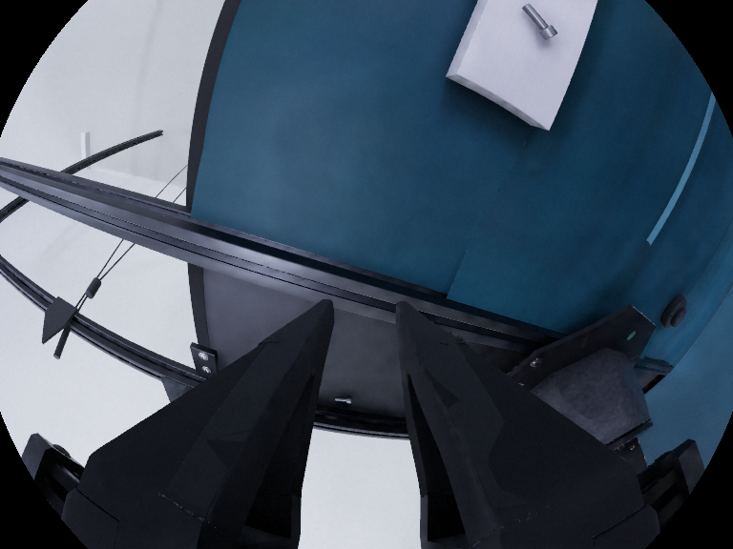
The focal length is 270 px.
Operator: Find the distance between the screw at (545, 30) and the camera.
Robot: ~5.2 cm
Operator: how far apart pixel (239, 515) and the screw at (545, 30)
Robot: ~14.8 cm
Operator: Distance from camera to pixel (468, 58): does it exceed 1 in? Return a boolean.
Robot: true
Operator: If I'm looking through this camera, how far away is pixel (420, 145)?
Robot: ~10.2 cm
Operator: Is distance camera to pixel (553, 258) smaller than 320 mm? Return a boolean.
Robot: true
